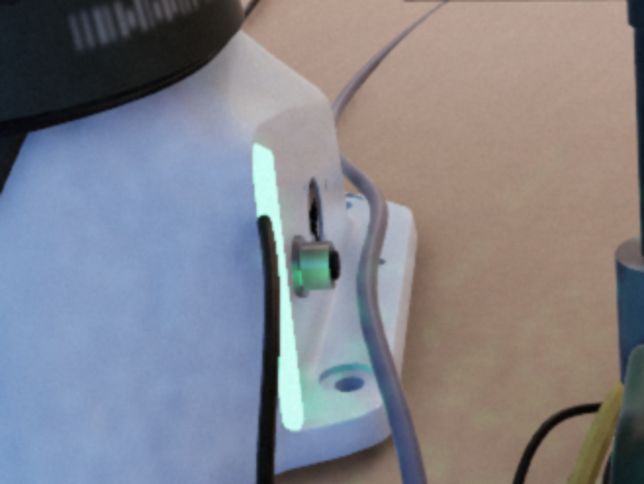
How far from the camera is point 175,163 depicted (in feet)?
1.24

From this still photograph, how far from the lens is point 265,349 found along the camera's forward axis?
0.34m

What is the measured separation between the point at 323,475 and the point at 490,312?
0.329 ft

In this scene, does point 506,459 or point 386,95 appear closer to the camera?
point 506,459

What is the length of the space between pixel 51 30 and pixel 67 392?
8.9cm

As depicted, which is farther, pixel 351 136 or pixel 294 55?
pixel 294 55

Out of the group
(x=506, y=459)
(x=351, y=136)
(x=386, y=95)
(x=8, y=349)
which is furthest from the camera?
(x=386, y=95)

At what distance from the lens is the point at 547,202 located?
0.56 meters

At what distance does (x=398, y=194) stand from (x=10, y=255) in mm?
241

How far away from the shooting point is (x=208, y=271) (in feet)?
1.26

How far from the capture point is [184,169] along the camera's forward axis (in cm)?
37.8

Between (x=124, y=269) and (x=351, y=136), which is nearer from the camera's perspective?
(x=124, y=269)

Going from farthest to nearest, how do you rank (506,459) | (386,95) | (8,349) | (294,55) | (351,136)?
(294,55)
(386,95)
(351,136)
(506,459)
(8,349)

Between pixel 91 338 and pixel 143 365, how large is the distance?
0.050ft

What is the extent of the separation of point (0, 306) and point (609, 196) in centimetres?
26.1

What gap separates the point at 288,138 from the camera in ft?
1.42

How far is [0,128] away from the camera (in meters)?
0.35

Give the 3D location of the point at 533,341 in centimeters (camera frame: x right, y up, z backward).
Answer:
(6.3, -3.0, -46.3)

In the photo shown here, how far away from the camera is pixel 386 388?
1.182 feet

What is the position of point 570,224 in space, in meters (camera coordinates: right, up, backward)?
(0.086, 0.006, -0.539)

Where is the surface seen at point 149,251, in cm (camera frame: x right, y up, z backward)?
(-4.2, -0.2, -37.7)

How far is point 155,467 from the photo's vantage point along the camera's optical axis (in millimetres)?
387

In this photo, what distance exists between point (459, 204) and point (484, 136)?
0.235 feet
